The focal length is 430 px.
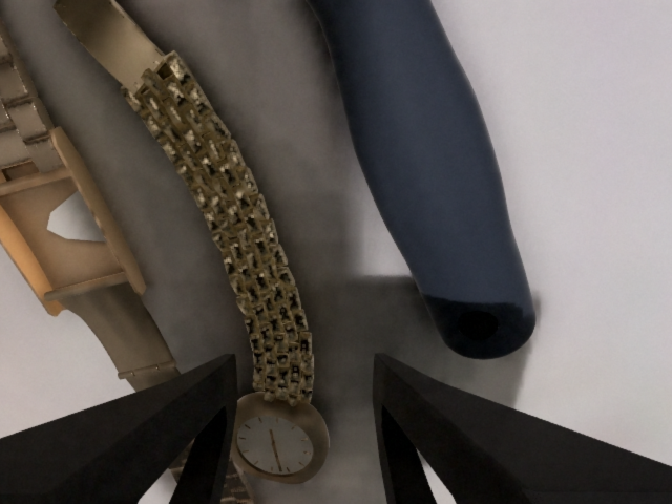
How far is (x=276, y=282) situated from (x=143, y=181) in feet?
0.132

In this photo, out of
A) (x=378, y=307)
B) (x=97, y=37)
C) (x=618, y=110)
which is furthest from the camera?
(x=378, y=307)

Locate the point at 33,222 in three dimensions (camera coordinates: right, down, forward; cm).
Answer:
(-7.6, -0.7, 10.3)

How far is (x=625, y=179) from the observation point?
0.107m

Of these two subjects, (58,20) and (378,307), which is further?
(378,307)

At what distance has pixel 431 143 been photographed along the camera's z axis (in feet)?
0.247

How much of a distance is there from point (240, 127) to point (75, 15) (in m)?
0.037

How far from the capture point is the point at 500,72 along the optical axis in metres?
0.094

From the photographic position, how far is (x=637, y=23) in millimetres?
91

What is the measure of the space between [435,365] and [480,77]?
82 mm

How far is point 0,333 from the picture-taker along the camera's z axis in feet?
0.389

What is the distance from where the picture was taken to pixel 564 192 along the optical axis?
108 mm

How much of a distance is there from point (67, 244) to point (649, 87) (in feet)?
0.464

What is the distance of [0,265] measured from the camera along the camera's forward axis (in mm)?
108

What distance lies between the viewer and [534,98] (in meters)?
0.097

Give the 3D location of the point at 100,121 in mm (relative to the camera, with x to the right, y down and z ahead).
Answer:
(-53, -29, 93)

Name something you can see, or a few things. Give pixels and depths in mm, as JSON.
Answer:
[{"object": "blue handled screwdriver", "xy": [411, 125], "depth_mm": 74}, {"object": "large gold watch", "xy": [26, 176], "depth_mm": 93}, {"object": "small gold watch", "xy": [184, 127], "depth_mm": 89}]

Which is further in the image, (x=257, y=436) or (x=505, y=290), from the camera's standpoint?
(x=257, y=436)
